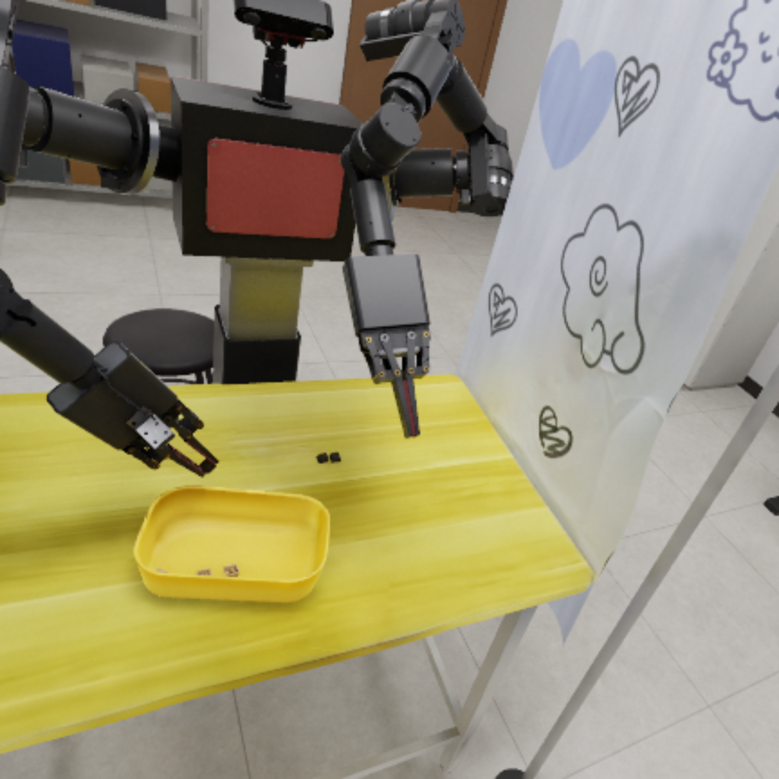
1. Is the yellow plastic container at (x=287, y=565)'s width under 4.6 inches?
No
